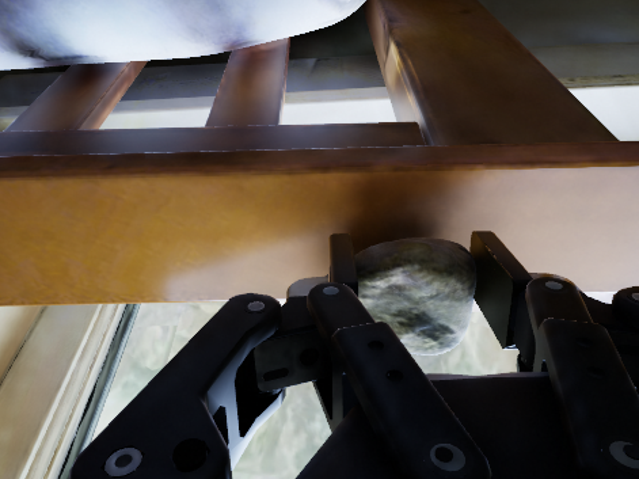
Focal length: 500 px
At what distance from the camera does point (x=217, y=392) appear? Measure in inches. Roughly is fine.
4 inches

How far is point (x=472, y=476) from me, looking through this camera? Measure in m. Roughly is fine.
0.07 metres

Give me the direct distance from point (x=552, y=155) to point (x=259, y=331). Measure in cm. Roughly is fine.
11 centimetres

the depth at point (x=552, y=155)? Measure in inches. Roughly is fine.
6 inches

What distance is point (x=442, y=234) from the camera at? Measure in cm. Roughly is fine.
18 centimetres

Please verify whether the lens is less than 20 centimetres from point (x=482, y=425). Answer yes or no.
Yes

